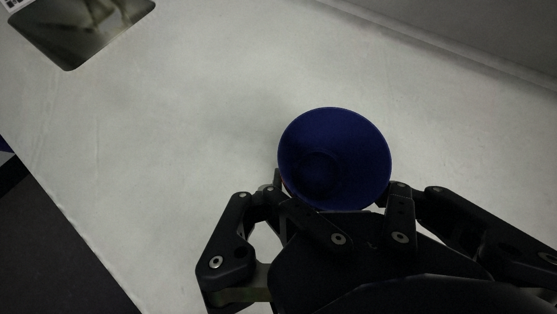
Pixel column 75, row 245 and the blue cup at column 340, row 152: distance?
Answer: 69.6 inches.
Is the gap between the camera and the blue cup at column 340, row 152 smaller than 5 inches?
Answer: No.
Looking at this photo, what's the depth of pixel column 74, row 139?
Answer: 11.5 inches.
